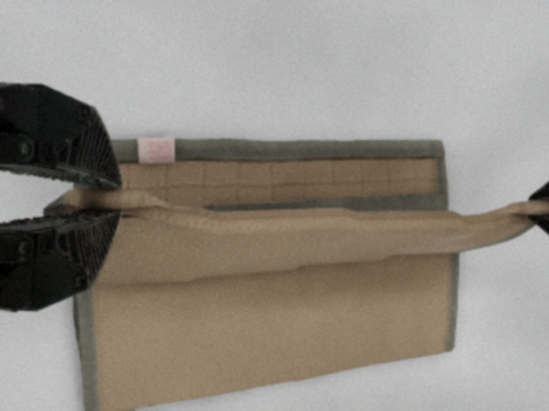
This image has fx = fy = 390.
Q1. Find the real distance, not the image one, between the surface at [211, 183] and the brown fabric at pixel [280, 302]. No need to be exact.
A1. 11 cm

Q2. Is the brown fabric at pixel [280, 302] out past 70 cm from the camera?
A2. No

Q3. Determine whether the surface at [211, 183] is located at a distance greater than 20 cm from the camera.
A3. Yes

